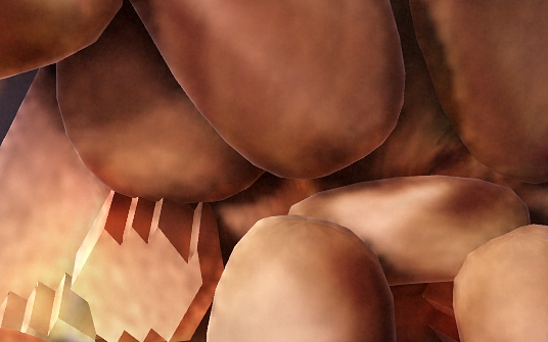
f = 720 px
<question>How far does the camera sit from the spot at column 218, row 209, in centimeters? A rough figure will do. Leave out the unit.</question>
<answer>14</answer>
<question>Please report the distance between the lens and the spot at column 201, row 294. Give it in centimeters. A rough figure will do. Leave out the unit.</question>
<answer>13</answer>
<question>In terms of depth, which comes first from the camera: the spot at column 308, row 80 or the spot at column 130, row 186?</question>
<answer>spot at column 308, row 80</answer>
<question>camera to the spot at column 392, row 116 distance pls
Give it in centimeters. A rough figure will do. Leave out the unit.</question>
<answer>12</answer>
<question>Let me know the depth of the spot at column 477, row 209. Give it in centimeters. A rough figure will do. Leave out the unit.</question>
<answer>12</answer>
<question>Guess how far the spot at column 363, row 279 is from the lens. Give it in centimeters. A rough figure will do. Leave out the unit.</question>
<answer>11</answer>
